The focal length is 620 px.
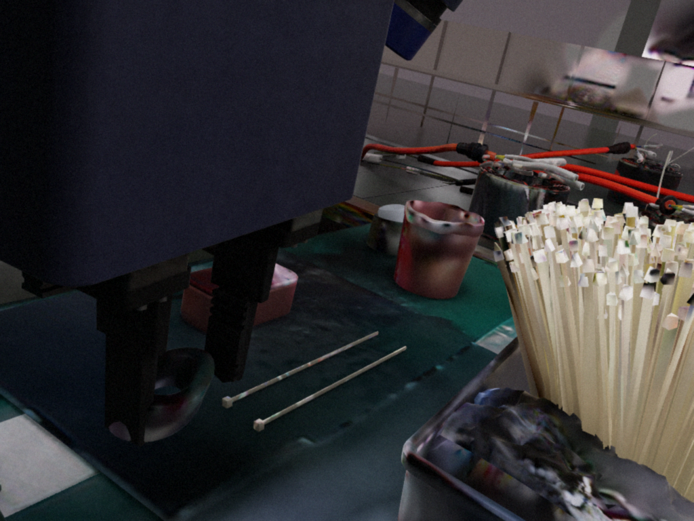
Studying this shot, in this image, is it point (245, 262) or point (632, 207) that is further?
point (632, 207)

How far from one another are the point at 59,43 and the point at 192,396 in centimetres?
13.1

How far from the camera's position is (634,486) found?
0.827 ft

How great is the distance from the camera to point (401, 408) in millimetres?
385

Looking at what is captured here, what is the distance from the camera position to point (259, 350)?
416 millimetres

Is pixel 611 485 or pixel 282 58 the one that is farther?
pixel 611 485

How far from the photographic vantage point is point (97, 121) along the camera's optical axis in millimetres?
128

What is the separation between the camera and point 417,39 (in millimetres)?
481

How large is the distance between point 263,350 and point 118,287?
262 millimetres

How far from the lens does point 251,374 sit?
38.7cm

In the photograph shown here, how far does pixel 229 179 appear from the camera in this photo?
0.17 meters

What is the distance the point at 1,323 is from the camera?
386 mm

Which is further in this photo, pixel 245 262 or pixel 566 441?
pixel 566 441

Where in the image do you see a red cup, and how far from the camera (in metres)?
(430,226), 0.521 metres

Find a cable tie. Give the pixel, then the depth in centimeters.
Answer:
[261,425], 33.5 centimeters

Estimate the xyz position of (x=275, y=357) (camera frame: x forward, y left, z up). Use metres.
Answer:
(0.412, 0.048, -0.065)

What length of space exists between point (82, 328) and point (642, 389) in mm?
327

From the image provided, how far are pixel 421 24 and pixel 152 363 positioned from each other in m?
0.37

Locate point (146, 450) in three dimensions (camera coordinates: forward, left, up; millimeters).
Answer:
(306, 100, -94)
